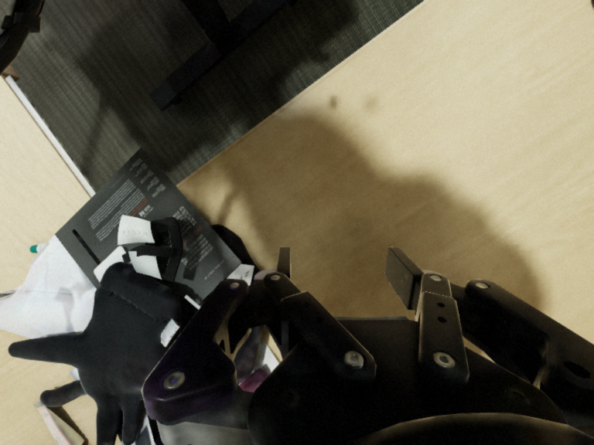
The spot at (57, 205) lies at roughly 33.2 centimetres from the camera.
Measured from the camera, the black glove located at (103, 360) is 23.1 centimetres away.
In this photo, of the spot at (547, 375) and the spot at (139, 12), the more distant one is the spot at (139, 12).
In camera coordinates, the spot at (434, 80) has a depth of 21.3 centimetres.
The z-distance from the camera to the spot at (250, 103) is 94.9 centimetres.
